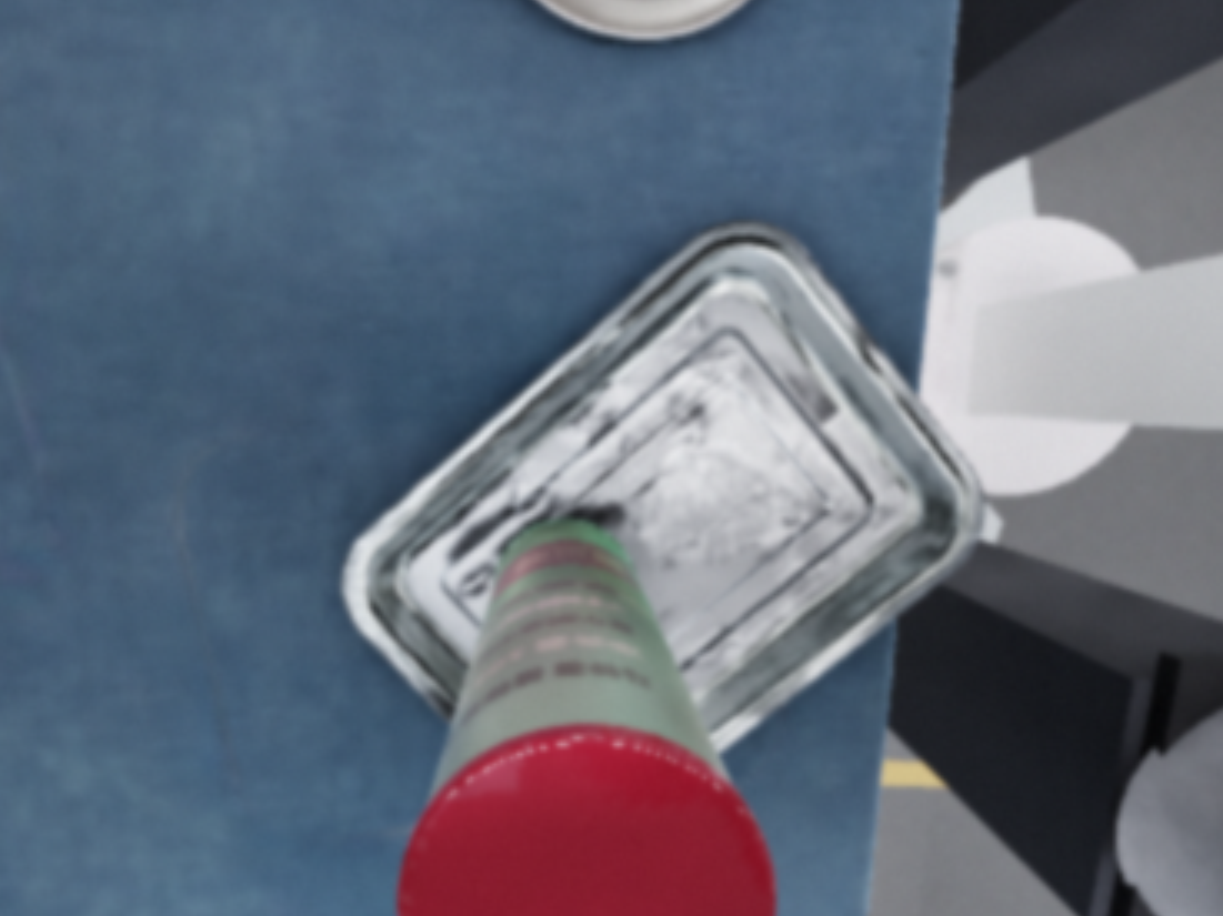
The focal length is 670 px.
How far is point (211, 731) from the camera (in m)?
0.329
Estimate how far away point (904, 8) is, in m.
0.276
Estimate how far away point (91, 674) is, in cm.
32.4
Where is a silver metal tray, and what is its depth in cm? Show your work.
Position in the image: (764, 451)
Edges: (534, 379), (790, 699)
Size in pixels = √((790 − 534)² + (699 − 379)²) = 410 px
Actual size ≈ 18.7 cm
Depth = focal length × actual size / size in pixels = 670 × 18.7 / 410 = 30.6 cm
